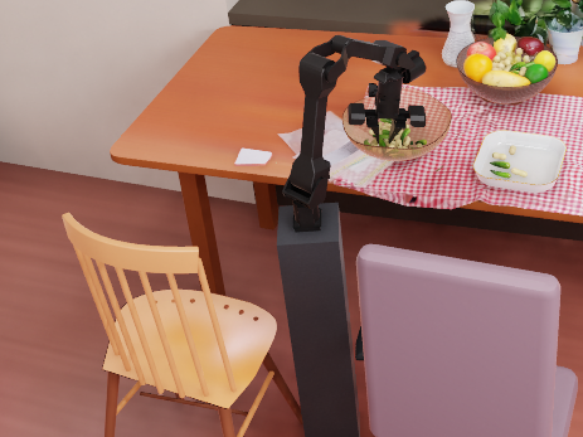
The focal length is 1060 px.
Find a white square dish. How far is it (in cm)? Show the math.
Pixel: (544, 170)
Edges: (477, 155), (561, 167)
Apparent size = sqrt((561 - 477)^2 + (167 - 155)^2) = 85 px
Real size: about 20.1 cm
Distance from the camera = focal length * real size / apparent size = 1060 * 20.1 / 85 = 250.7 cm
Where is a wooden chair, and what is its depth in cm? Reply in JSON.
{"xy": [232, 349], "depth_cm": 254.9}
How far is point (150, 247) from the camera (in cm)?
212.8
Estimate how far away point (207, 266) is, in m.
3.162
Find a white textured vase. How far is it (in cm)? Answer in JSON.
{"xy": [456, 15], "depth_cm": 289.0}
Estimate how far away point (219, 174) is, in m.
2.646
